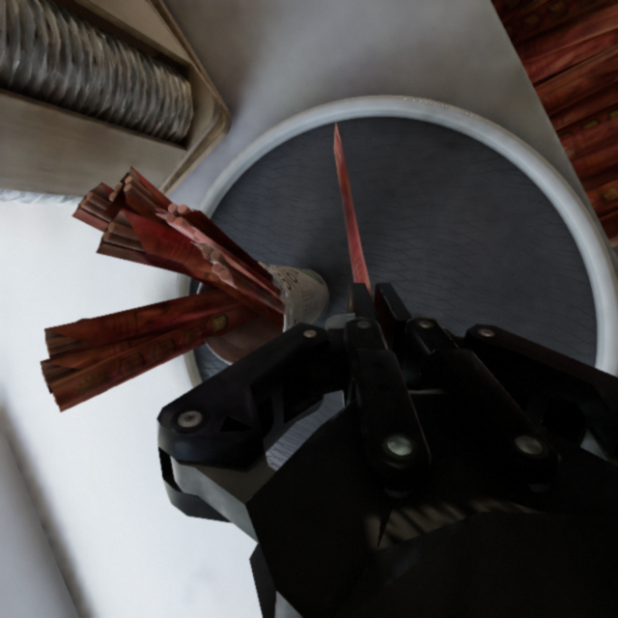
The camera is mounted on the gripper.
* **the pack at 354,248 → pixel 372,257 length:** 17.7 centimeters
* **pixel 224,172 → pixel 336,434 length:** 38.4 centimeters
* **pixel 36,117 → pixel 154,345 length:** 20.3 centimeters
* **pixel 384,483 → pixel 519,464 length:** 2.6 centimeters
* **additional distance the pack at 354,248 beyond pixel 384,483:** 12.9 centimeters
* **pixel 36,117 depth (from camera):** 29.6 centimeters
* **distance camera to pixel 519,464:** 7.1 centimeters
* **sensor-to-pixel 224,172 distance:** 41.2 centimeters
